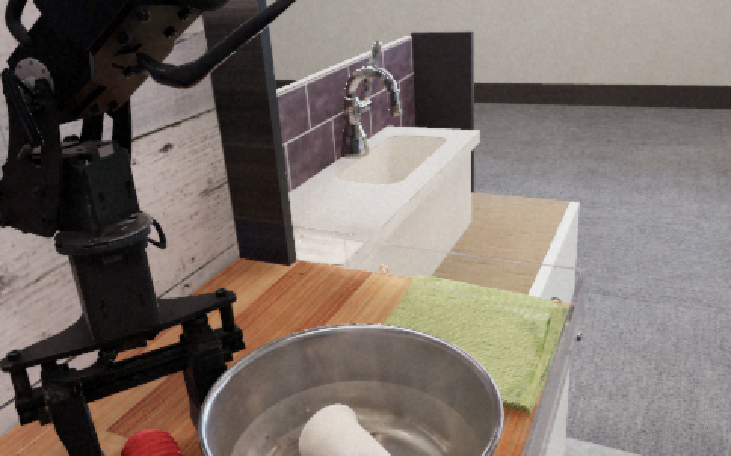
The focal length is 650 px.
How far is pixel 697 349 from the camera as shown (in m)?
1.315

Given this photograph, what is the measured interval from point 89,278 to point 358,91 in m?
0.534

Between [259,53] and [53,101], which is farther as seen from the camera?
[259,53]

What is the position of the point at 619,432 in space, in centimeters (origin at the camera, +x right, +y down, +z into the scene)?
(41.9, 33.8, 111.7)

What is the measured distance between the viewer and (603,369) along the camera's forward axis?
1274mm

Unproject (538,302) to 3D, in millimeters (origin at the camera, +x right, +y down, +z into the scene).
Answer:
(106, 46, 410)

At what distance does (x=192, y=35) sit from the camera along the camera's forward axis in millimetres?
429

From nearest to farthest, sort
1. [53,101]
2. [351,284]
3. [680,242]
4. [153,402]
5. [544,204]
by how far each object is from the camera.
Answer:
[53,101], [153,402], [351,284], [544,204], [680,242]

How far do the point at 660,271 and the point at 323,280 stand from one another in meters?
1.359

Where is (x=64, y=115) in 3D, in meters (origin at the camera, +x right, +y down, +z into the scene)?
(-0.114, -0.043, 0.241)

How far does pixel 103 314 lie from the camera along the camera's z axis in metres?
0.270

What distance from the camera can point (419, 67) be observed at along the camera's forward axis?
2.955 feet

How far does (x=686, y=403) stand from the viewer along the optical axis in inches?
46.17

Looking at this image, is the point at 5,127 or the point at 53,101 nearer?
the point at 53,101

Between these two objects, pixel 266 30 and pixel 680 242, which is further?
pixel 680 242

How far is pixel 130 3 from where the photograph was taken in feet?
0.632

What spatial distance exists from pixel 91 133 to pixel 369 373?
0.172 meters

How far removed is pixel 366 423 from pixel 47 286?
18.6 cm

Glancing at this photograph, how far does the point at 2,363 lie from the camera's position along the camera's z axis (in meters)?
0.264

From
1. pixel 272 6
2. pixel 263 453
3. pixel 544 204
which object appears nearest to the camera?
pixel 272 6

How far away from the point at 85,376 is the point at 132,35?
14.1 cm

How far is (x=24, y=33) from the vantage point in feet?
0.751

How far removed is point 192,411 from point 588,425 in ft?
3.183
